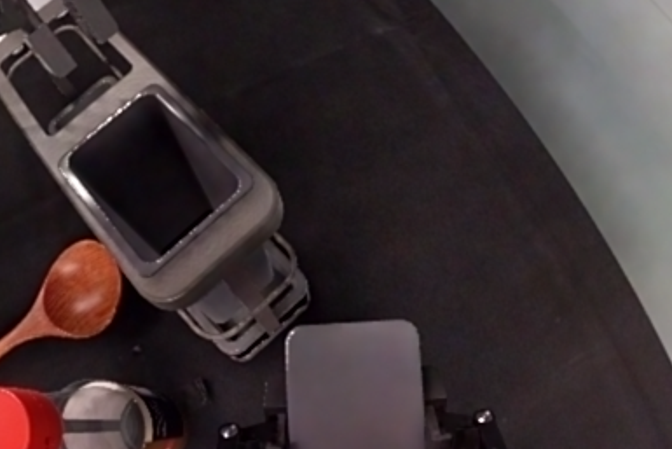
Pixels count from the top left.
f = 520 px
<question>Measure the sideways offset of the wooden spoon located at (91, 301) from the jaws. Measure in millimeters. Return JSON. Use signs: + is left.</question>
<answer>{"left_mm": 162}</answer>
<question>Measure the sideways offset of the bottle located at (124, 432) from the jaws. Measure in millimeters. Return JSON. Use signs: + is left.</question>
<answer>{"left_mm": 95}</answer>
<question>Measure the sideways offset of the utensil holder located at (199, 255) from the jaws. Measure in millimeters. Return JSON. Positive means left.</question>
<answer>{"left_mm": 52}</answer>
<question>Measure the sideways offset of the utensil cup located at (154, 159) from the jaws. Measure in millimeters. Return JSON. Use signs: + is left.</question>
<answer>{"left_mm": 86}</answer>
